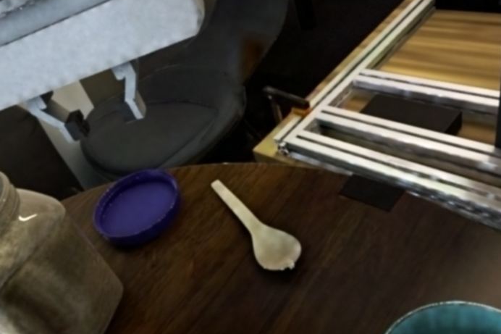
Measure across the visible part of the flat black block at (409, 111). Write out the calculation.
Physical size ≈ 15.3 cm
Endpoints: (369, 102), (461, 124)
Apparent size = sqrt((461 - 369)^2 + (124 - 102)^2) = 95 px
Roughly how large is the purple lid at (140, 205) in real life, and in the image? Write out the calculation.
Physical size ≈ 9.4 cm
Endpoints: (100, 232), (176, 182)
Apparent size = sqrt((176 - 100)^2 + (232 - 182)^2) = 91 px
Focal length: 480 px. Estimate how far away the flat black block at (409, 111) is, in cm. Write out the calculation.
Depth = focal length * physical size / apparent size = 480 * 15.3 / 95 = 77.3 cm
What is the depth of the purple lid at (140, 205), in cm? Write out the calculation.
Depth = focal length * physical size / apparent size = 480 * 9.4 / 91 = 49.6 cm
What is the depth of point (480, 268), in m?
0.345
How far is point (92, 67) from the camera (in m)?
0.318
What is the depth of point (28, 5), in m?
0.295
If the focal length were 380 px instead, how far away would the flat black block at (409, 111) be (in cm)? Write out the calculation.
Depth = focal length * physical size / apparent size = 380 * 15.3 / 95 = 61.2 cm
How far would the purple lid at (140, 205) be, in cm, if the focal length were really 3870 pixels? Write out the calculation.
Depth = focal length * physical size / apparent size = 3870 * 9.4 / 91 = 399.8 cm
